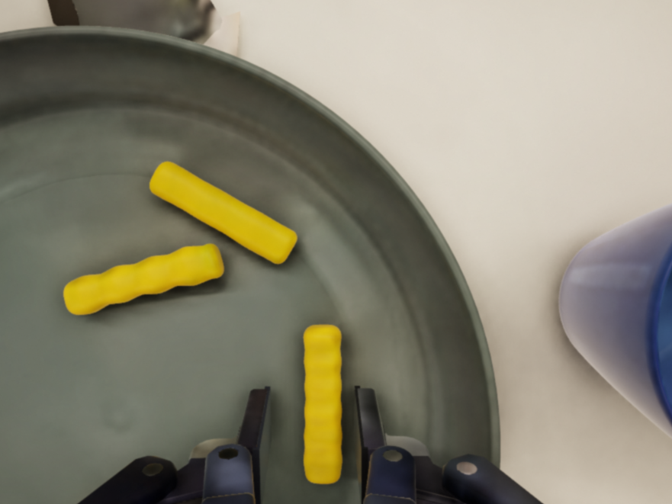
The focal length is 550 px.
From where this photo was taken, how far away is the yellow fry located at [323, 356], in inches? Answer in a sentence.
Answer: It's about 7.1 in away.
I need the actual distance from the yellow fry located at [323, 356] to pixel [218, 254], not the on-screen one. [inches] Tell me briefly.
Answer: 1.9 in
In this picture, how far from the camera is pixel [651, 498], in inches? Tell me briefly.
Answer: Roughly 8.0 in from the viewpoint.
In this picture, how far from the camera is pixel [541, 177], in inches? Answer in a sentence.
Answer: I'd say 7.9 in.
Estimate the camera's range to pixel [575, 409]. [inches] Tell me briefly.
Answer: Estimated at 7.9 in.
